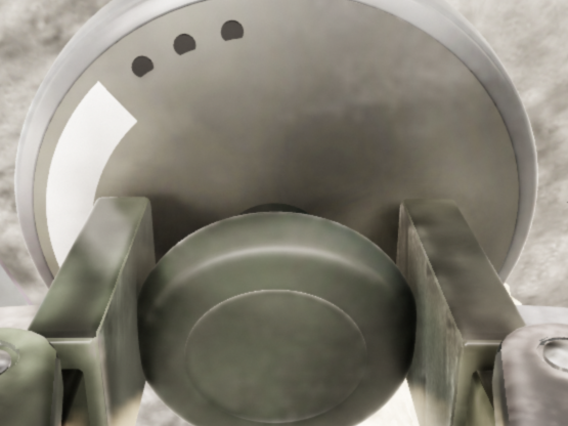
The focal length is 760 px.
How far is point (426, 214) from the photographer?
0.098 metres

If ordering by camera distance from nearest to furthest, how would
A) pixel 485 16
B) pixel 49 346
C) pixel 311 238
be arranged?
pixel 49 346 → pixel 311 238 → pixel 485 16

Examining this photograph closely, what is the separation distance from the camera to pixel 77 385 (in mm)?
70

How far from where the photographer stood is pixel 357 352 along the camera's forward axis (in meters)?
0.094

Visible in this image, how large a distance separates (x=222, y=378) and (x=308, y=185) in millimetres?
29

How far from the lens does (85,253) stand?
87mm

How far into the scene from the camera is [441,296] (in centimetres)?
8.0

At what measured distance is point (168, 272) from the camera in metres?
0.089

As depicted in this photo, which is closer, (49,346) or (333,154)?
(49,346)

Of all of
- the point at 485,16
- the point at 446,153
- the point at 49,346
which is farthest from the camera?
the point at 485,16

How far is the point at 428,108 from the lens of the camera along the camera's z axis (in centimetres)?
10.3

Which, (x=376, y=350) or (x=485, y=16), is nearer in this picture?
(x=376, y=350)

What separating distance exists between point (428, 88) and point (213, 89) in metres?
0.029

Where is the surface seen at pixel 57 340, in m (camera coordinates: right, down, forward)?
(-0.021, 0.012, 0.072)

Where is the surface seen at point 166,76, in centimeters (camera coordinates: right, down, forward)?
(-1.6, -1.8, 10.0)

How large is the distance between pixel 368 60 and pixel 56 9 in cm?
12.4

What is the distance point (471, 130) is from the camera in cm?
10.5

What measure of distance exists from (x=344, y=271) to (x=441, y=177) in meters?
0.029

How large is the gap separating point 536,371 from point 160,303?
4.5cm

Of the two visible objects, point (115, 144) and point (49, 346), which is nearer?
point (49, 346)

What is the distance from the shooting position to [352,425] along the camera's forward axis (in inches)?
4.00

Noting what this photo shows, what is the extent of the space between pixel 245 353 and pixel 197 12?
0.044m

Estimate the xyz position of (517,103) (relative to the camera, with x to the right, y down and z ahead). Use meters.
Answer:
(0.032, -0.015, 0.106)
